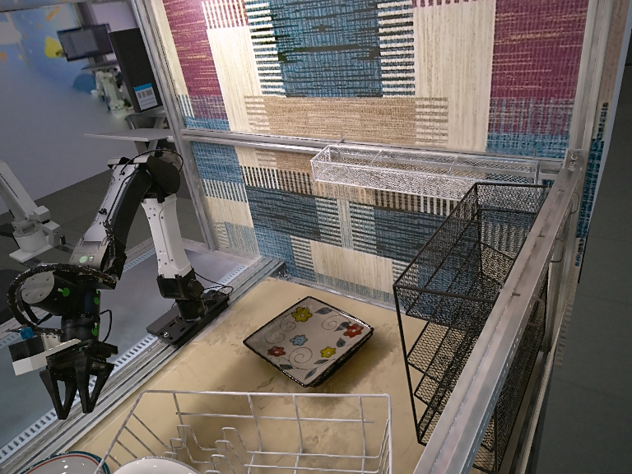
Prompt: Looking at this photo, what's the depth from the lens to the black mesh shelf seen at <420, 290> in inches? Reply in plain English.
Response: The black mesh shelf seen at <420, 290> lies at roughly 20 inches from the camera.

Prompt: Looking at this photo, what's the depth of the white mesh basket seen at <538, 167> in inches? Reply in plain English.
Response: The white mesh basket seen at <538, 167> lies at roughly 29 inches from the camera.

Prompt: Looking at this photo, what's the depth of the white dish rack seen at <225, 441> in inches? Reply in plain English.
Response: The white dish rack seen at <225, 441> lies at roughly 28 inches from the camera.

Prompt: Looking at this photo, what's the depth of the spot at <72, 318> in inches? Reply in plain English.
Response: The spot at <72, 318> lies at roughly 28 inches from the camera.

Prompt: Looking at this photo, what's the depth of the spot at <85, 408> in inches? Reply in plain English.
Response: The spot at <85, 408> lies at roughly 26 inches from the camera.

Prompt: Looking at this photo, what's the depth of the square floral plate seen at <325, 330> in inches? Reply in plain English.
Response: The square floral plate seen at <325, 330> lies at roughly 38 inches from the camera.

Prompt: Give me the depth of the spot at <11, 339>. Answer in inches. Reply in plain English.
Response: The spot at <11, 339> is at a depth of 46 inches.

